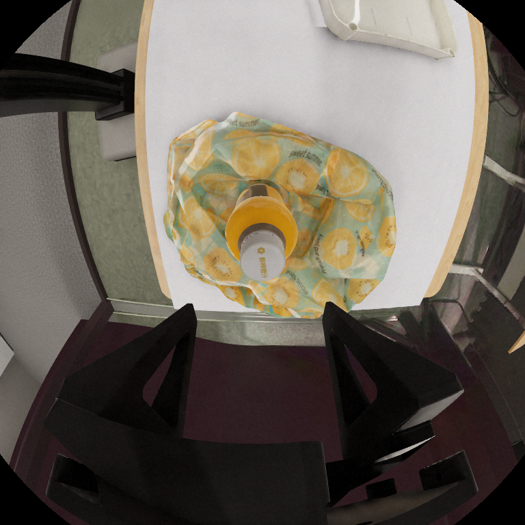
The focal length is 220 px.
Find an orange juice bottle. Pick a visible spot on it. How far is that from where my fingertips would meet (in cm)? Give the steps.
Where the fingertips would meet: pixel (259, 312), depth ~ 11.5 cm
Orange juice bottle: pixel (249, 217), depth ~ 16.1 cm
Ahead = object depth - fingertip depth = 16.1 - 11.5 = 4.6 cm
Right of the fingertips ~ -0.8 cm
Down from the fingertips ~ -5.9 cm
Distance = sqrt(ahead**2 + right**2 + down**2) = sqrt(4.6**2 + (-0.8)**2 + (-5.9)**2) = 7.5 cm
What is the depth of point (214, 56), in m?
0.182
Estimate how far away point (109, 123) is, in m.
0.563
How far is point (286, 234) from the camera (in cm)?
16.7
